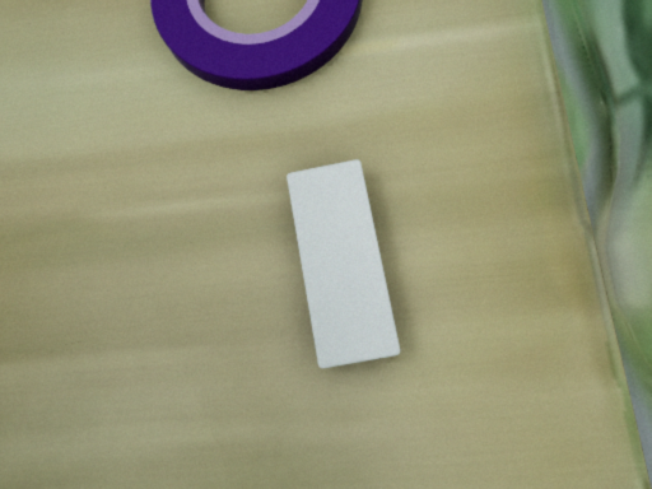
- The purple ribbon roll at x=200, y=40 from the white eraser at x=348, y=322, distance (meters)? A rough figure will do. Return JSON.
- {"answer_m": 0.10}
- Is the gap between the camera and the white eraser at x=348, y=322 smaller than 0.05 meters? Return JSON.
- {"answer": false}
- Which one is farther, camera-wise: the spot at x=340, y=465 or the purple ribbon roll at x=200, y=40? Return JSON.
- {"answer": "purple ribbon roll at x=200, y=40"}
